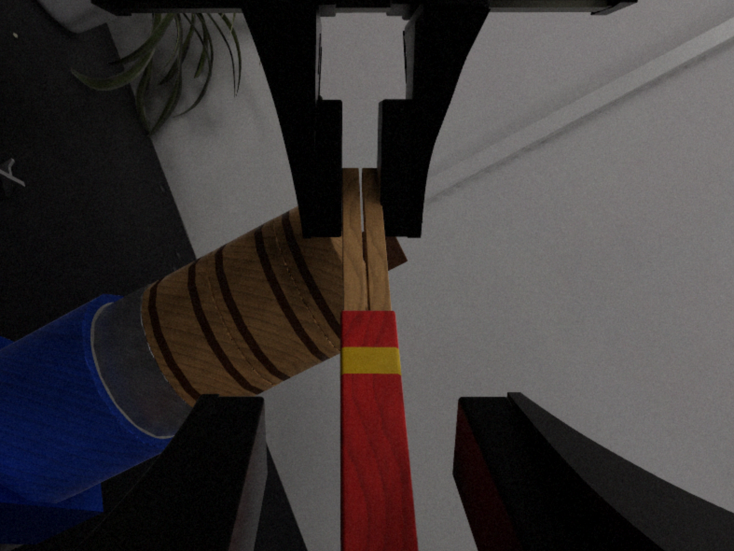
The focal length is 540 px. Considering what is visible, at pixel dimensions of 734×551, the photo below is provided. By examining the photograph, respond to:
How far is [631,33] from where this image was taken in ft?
2.463

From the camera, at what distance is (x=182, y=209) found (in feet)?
2.695

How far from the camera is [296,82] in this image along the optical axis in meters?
0.157

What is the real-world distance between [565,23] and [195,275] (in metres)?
0.728

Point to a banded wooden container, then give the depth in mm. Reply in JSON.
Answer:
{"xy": [195, 321], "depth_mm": 228}

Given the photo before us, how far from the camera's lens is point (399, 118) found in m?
0.172

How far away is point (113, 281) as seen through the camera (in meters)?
0.538

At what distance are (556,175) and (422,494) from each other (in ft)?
1.458

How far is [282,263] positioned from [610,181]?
23.87 inches

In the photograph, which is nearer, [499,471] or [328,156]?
[499,471]

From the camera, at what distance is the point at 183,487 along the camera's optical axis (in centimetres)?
8.2

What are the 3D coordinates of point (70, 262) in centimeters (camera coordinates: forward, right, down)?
(48.1, -27.5, -1.2)

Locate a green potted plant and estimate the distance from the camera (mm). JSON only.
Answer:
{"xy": [144, 86], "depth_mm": 853}

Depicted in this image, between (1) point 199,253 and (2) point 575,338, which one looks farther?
(1) point 199,253

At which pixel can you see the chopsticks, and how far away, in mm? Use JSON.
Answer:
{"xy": [373, 463], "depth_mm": 115}

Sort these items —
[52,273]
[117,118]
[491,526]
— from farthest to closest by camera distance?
1. [117,118]
2. [52,273]
3. [491,526]

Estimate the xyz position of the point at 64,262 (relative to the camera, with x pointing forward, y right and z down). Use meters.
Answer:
(0.473, -0.275, -0.011)

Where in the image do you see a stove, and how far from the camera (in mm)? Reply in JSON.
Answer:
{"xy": [24, 405], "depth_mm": 227}

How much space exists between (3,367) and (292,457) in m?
0.514

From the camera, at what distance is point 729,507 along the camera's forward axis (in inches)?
24.02

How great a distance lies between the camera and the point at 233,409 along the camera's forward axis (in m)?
0.104
